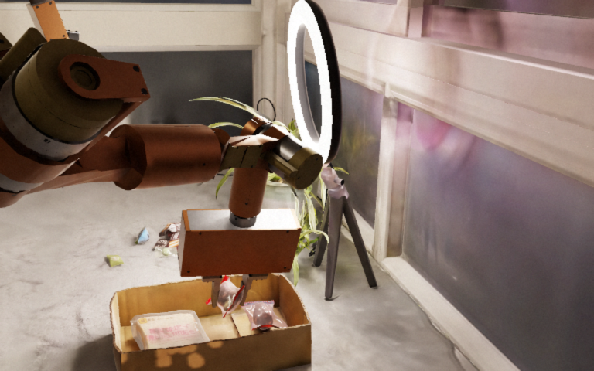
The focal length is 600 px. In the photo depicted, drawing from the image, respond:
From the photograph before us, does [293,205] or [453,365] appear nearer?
[453,365]

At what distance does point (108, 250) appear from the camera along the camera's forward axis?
1.190 m

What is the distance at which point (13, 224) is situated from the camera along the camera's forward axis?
130.7 cm

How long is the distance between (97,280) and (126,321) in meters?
0.186

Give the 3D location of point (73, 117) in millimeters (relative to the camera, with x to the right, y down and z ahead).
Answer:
(-134, -41, 362)

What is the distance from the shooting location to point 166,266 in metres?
1.132

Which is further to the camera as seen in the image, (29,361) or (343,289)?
(343,289)

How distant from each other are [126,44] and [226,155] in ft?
3.696

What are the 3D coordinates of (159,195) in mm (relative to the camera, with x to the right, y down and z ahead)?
(-341, 24, 1503)

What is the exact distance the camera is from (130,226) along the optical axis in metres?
1.311

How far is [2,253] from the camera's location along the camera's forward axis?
1.171 metres

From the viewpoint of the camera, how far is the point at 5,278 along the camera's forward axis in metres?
1.072

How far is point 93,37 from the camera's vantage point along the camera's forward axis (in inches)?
62.97

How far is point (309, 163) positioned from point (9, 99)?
363 mm

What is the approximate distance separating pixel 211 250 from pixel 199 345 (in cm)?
12.2

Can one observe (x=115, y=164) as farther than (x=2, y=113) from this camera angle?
Yes

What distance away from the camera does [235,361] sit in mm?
806

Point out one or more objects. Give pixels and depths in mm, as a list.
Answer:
- ring light [330, 103]: 848 mm
